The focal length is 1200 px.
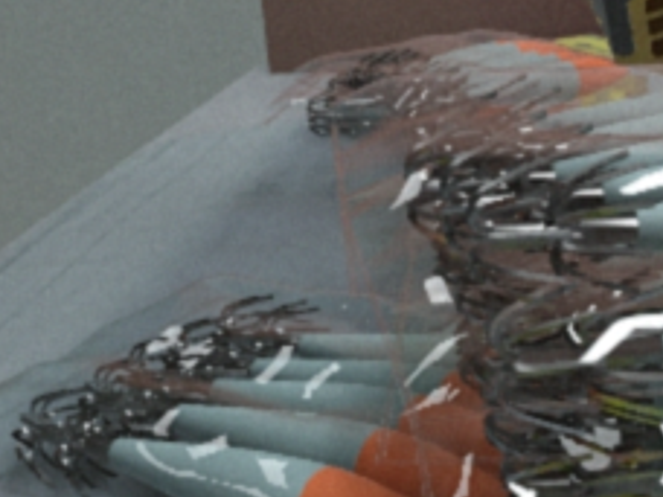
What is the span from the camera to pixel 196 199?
1.490 feet

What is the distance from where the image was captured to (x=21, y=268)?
1.294ft

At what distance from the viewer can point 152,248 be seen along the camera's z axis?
1.324ft

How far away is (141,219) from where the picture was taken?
0.435 m

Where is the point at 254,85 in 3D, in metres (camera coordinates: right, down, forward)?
(-0.038, -0.084, 0.647)

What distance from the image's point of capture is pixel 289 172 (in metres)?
0.479

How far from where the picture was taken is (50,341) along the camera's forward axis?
0.335 m

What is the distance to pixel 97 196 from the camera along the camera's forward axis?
468 millimetres

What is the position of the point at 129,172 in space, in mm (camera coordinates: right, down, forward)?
(-78, -29, 496)

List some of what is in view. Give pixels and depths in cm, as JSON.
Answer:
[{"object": "bagged jig pack", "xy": [472, 187], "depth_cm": 15.7}]

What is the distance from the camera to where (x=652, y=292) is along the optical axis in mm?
162
